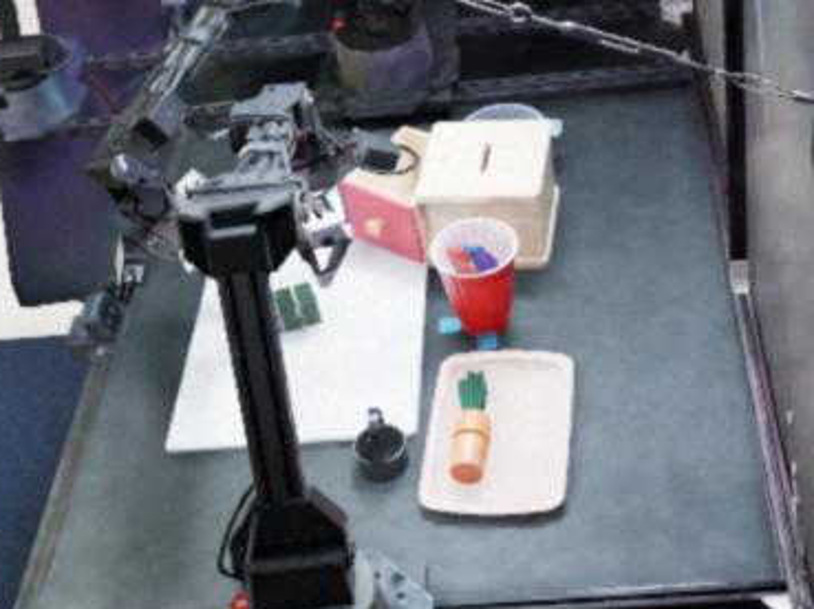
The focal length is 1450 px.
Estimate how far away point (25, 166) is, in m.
2.389
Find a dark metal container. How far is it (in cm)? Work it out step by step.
Location: (365, 442)
Edge pixels: (380, 408), (380, 483)
Apparent span = 483 - 408 = 75 px
Physical span ~ 7.6 cm
Distance from the camera = focal length * physical span / apparent span = 1450 * 7.6 / 75 = 146.9 cm
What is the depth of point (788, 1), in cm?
114.7
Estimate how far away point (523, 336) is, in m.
1.657
